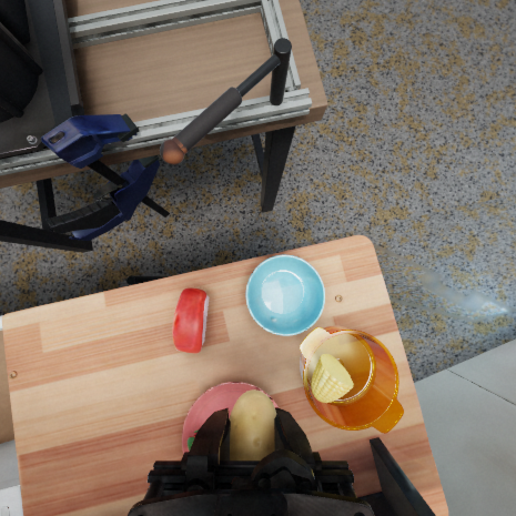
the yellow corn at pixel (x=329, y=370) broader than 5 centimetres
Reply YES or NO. NO
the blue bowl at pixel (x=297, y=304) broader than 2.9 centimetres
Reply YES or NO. YES
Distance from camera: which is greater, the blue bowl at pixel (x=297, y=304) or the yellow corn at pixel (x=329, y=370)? The blue bowl
